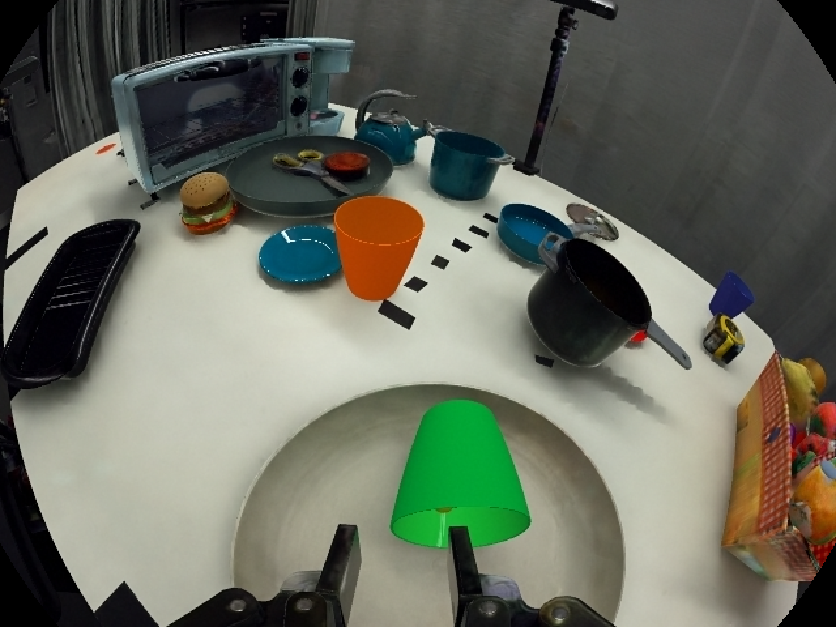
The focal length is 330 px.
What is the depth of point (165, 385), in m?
0.214
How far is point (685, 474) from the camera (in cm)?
23.1
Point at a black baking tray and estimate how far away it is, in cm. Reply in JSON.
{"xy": [56, 338], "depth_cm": 19.9}
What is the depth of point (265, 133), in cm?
45.7
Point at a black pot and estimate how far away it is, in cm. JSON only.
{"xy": [609, 311], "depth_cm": 23.1}
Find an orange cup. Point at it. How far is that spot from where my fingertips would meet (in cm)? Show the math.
Where the fingertips would meet: pixel (402, 542), depth ≈ 10.5 cm
Orange cup: pixel (378, 231), depth ≈ 32.1 cm
Forward = object depth - fingertip depth = 32.1 - 10.5 = 21.6 cm
Right of the fingertips ≈ -3.4 cm
Down from the fingertips ≈ -17.0 cm
Straight-line distance = √(forward² + right² + down²) = √(21.6² + (-3.4)² + (-17.0)²) = 27.7 cm
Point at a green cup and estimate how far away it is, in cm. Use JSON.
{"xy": [447, 456], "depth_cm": 15.9}
